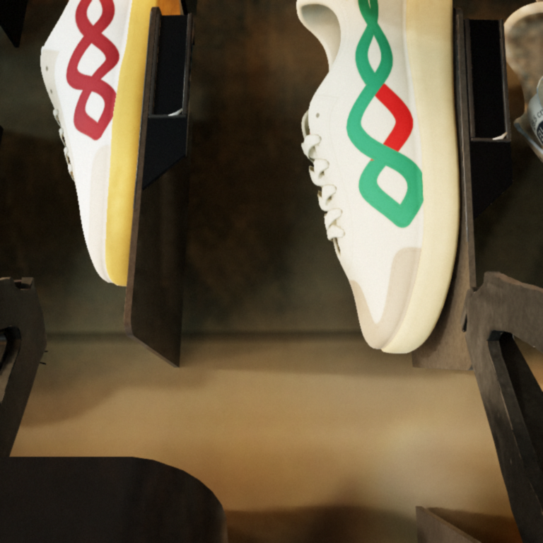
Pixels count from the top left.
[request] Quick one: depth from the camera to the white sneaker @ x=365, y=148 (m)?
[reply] Looks like 0.310 meters.
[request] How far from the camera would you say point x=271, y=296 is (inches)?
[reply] About 16.0 inches from the camera.
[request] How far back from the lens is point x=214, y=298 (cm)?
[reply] It's roughly 40.7 centimeters from the lens.
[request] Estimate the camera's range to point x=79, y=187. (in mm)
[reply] 331 millimeters from the camera.
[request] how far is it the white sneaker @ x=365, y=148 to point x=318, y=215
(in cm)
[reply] It's about 12.3 centimeters.
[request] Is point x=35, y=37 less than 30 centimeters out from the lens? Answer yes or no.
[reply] no
